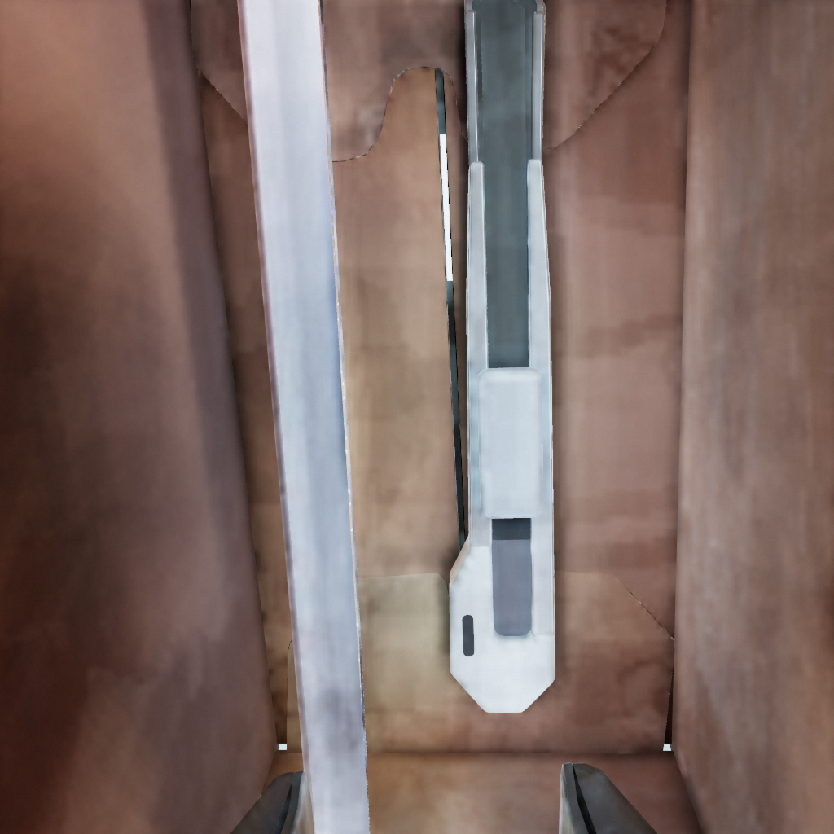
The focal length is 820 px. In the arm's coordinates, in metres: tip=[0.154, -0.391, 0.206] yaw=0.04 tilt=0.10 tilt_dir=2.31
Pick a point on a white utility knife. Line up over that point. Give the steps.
White utility knife: pixel (500, 196)
Going straight down, the gripper lands at: (451, 481)
Gap right in the image ≈ 0.013 m
Gap up in the image ≈ 0.067 m
Image right, in the arm's axes = (cos(yaw), sin(yaw)) = (cos(0.04), sin(0.04)) = (0.999, 0.040)
Image up, in the arm's axes = (-sin(yaw), cos(yaw)) = (-0.040, 0.999)
Move = gap right × image right + gap up × image up = 0.013 × (0.999, 0.040) + 0.067 × (-0.040, 0.999) = (0.010, 0.067) m
New position = tip + move = (0.154, -0.391) + (0.010, 0.067) = (0.164, -0.324) m
Distance to move = √(0.010² + 0.067²) = 0.068 m
Lined up before the move (within 0.02 m)? 0.068 ≥ 0.02, so no
